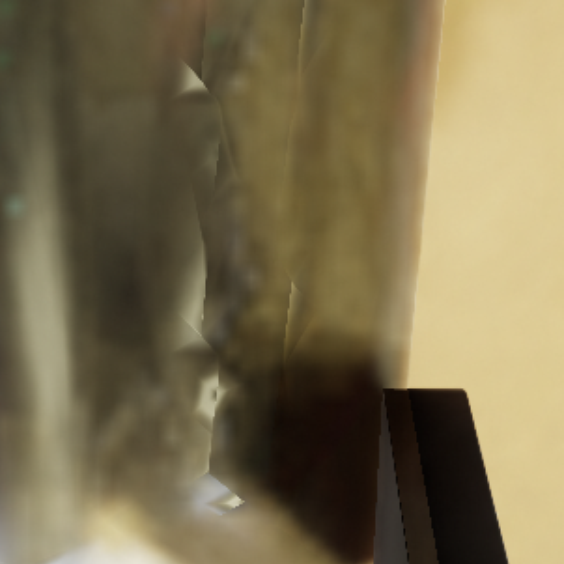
What's the camera's distance to the spot at (213, 374)? I need it in centimeters.

9.1

how far is it the spot at (213, 374) to the spot at (245, 103)
I need it in centimeters.

2.2

Tell me the distance between the camera and the spot at (531, 353). I need it in centimeters.

18.7

Depth of the spot at (245, 103) from the viewer? I need it in centimeters.

8.1

Looking at this photo, what's the depth of the spot at (10, 303)? I need it in centimeters.

8.5

I'd like the distance from the camera to the spot at (183, 445). I need it in centimeters.

9.3

